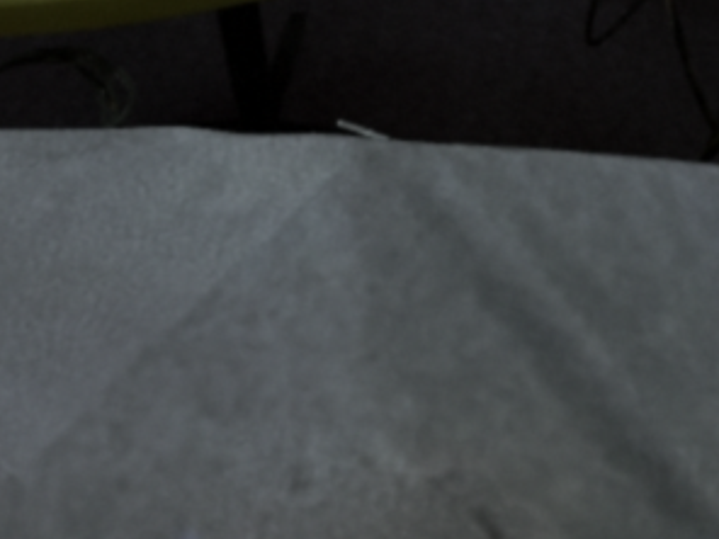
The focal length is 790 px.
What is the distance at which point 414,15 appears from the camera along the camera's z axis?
1.459 meters

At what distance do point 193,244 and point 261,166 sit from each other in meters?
0.047

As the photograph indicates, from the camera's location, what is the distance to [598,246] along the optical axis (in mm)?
314

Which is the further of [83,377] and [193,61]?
[193,61]

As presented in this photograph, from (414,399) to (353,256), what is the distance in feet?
0.216

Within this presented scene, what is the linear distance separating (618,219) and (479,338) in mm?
82

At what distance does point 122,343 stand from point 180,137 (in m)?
0.104

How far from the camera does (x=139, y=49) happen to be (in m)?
1.448

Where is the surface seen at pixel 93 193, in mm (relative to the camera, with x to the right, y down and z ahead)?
(-120, -33, 343)

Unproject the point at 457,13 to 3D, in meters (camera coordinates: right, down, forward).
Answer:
(0.178, -0.491, 1.459)

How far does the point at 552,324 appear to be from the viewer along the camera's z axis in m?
0.296

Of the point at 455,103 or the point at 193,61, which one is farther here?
the point at 193,61

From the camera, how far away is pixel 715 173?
0.331 m

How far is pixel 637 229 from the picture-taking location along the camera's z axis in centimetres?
31.7

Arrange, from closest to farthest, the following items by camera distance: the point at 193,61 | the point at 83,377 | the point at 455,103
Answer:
the point at 83,377 → the point at 455,103 → the point at 193,61

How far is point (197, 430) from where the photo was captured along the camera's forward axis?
11.13 inches

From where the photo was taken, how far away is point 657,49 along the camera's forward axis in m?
1.392

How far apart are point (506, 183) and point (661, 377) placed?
0.350 ft

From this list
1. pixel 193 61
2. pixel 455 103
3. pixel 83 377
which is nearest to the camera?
pixel 83 377

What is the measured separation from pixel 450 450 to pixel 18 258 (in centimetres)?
20.0

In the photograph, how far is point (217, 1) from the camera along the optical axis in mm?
475

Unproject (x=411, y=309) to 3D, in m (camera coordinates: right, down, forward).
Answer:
(0.020, 0.015, 0.304)
